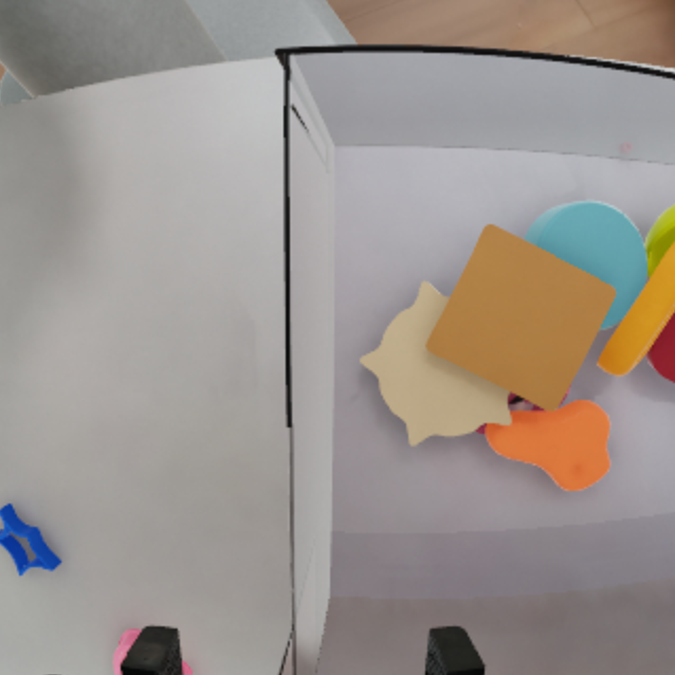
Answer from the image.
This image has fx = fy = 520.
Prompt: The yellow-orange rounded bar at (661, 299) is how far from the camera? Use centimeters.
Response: 17.5 centimeters

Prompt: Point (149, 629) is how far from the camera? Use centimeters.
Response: 9.6 centimeters

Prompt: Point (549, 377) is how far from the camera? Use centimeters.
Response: 18.1 centimeters

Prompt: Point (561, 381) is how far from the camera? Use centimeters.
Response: 17.9 centimeters

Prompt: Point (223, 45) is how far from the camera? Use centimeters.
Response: 55.3 centimeters

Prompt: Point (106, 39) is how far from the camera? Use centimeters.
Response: 33.2 centimeters

